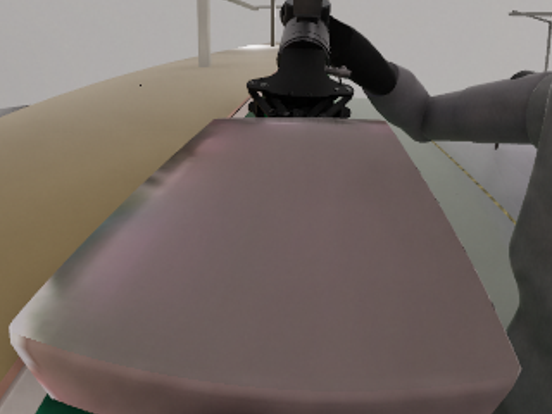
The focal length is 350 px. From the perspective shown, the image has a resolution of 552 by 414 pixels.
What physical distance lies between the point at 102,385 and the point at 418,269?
0.082 meters

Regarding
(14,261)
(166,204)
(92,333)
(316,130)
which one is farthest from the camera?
(316,130)

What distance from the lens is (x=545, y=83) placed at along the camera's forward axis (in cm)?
27.0

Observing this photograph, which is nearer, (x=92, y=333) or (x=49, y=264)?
(x=92, y=333)

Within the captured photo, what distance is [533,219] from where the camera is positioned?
24.2 centimetres

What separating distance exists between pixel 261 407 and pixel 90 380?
0.127 ft

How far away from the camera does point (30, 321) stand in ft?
0.222

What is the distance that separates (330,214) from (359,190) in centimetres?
2.2

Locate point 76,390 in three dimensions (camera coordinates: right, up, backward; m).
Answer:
(-0.049, -0.046, -0.068)

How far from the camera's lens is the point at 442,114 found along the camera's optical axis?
1.618 feet

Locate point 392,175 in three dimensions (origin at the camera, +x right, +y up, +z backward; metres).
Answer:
(0.049, 0.013, -0.140)

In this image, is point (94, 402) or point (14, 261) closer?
point (94, 402)

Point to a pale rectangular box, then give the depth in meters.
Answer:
(335, 309), 0.075 meters

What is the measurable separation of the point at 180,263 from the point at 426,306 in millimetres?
64

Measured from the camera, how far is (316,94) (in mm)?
265

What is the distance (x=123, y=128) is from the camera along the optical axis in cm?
36.6

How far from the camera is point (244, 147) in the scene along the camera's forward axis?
0.571 feet

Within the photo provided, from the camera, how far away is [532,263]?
9.47 inches
